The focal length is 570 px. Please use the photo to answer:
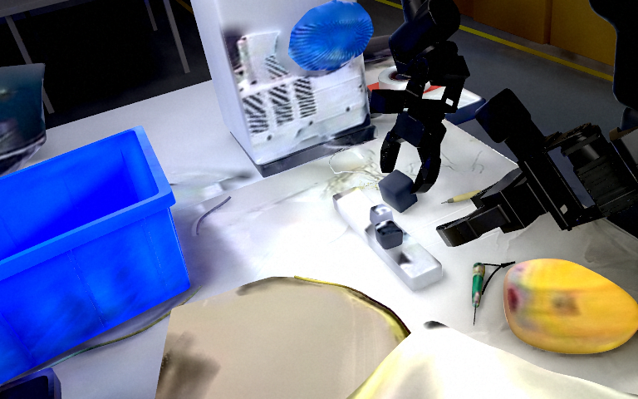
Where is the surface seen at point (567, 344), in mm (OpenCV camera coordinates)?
(335, 195, 774)

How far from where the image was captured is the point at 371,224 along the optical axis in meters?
1.044

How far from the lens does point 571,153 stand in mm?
610

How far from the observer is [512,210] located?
2.238 ft

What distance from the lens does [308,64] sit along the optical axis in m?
1.184

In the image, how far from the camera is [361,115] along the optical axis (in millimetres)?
1332

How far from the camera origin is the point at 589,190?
61.5 cm

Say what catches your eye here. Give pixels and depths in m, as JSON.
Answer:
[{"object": "green handled awl", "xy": [479, 282], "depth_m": 0.904}, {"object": "power strip", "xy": [398, 254], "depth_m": 0.962}, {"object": "dark rounded cube", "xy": [401, 189], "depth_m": 1.080}]

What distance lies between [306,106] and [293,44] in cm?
15.5

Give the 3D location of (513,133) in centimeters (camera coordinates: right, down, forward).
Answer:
(22.0, -7.5, 65.0)

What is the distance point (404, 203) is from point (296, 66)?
0.372 meters

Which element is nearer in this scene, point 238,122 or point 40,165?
point 40,165

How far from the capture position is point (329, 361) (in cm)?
74.4

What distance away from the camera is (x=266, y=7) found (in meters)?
1.124

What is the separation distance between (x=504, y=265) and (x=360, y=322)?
0.286 metres

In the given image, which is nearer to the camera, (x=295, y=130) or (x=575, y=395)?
(x=575, y=395)

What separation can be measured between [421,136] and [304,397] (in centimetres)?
51.4

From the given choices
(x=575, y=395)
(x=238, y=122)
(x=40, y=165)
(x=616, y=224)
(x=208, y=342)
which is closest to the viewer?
(x=575, y=395)
